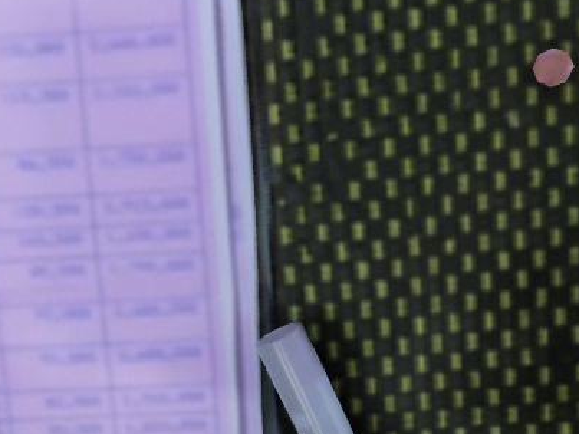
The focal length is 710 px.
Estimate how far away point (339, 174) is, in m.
0.16
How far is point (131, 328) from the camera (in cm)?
15.9
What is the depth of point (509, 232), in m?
0.16
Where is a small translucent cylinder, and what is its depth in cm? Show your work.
Pixel: (295, 370)
Edges: (297, 429), (341, 407)
Size in pixels = sqrt((341 - 297)**2 + (429 - 407)**2) = 49 px
True size ~ 1.1 cm
Distance = focal length * true size / size in pixels = 710 * 1.1 / 49 = 15.9 cm
